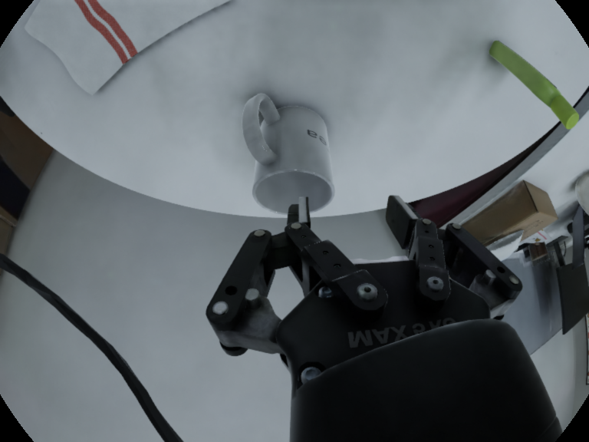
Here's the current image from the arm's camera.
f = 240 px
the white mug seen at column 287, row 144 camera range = 21.0 centimeters
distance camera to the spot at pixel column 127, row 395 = 41.3 centimeters
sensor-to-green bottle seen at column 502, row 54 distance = 12.4 centimeters
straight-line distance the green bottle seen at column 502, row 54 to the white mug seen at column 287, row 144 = 24.8 centimeters
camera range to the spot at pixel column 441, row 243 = 9.3 centimeters
